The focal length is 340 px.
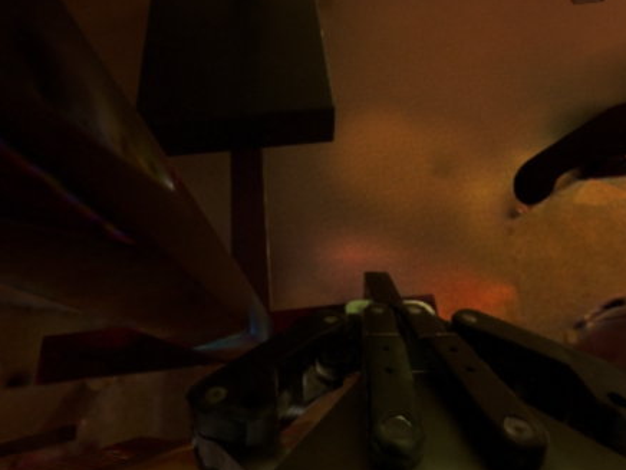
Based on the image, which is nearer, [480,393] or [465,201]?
[480,393]

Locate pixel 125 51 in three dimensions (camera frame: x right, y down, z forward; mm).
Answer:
(-535, -523, 994)

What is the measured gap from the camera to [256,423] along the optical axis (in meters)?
0.076

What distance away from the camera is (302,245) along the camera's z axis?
73.3 cm

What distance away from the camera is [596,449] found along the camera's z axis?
72mm

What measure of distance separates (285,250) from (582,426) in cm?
65.6

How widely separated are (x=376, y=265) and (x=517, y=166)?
0.445 m

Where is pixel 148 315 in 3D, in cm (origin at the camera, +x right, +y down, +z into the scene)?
(-11.0, 5.5, 22.7)

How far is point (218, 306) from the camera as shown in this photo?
0.233 m

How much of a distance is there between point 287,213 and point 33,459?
63.0cm

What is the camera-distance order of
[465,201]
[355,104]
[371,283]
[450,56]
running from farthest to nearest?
[450,56] → [355,104] → [465,201] → [371,283]

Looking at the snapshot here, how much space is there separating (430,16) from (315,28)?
0.562 meters

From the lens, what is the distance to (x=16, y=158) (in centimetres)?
8.5

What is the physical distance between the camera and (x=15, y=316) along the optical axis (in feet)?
2.202

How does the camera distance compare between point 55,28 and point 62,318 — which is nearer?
point 55,28

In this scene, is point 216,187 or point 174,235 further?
point 216,187

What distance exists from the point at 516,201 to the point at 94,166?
0.863 metres

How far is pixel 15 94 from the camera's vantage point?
3.11 inches

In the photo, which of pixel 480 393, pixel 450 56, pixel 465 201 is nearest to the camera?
pixel 480 393

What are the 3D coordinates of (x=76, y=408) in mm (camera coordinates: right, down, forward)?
(-422, 312, 600)

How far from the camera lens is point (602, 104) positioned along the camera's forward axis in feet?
2.967

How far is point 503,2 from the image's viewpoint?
1.089 meters

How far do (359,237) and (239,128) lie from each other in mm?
331
